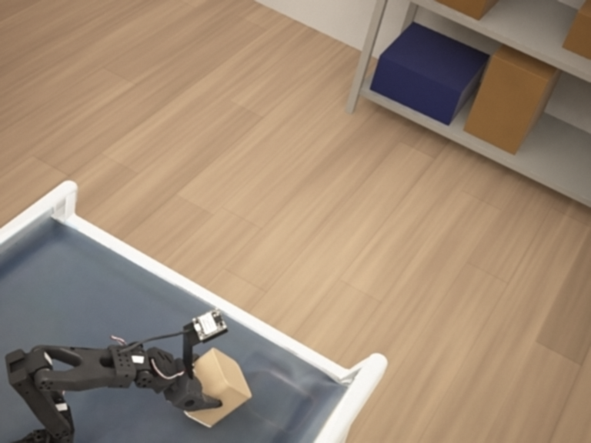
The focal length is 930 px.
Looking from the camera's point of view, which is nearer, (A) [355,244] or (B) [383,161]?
(A) [355,244]

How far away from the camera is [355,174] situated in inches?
125.06

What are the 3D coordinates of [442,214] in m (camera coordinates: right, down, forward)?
(0.491, -0.022, 3.109)

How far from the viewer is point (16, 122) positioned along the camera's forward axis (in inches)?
118.87

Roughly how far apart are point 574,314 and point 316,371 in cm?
155.0

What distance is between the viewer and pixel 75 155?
2.959 metres

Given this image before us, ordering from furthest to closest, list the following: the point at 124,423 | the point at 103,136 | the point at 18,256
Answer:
1. the point at 103,136
2. the point at 18,256
3. the point at 124,423

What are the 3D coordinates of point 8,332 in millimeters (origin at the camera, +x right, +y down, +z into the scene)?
(-463, 179, 1502)

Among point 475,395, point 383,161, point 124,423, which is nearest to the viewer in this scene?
point 124,423

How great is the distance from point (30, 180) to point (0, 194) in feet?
0.352

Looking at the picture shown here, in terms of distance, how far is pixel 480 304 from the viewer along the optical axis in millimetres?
2827

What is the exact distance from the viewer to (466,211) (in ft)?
10.333

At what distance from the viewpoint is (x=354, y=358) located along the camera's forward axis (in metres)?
2.570

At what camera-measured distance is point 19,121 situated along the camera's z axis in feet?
9.925

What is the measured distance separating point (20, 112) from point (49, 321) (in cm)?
168.8

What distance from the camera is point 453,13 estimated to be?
3034 millimetres

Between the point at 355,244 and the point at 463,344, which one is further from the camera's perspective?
the point at 355,244

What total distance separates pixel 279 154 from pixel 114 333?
1.696 meters

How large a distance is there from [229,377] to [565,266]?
1.929m

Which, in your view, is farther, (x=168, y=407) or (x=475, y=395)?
(x=475, y=395)

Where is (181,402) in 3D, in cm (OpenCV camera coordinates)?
(-15.7, 25.1, 129.4)

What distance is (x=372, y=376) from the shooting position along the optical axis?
5.072 ft

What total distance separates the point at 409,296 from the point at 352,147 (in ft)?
2.317
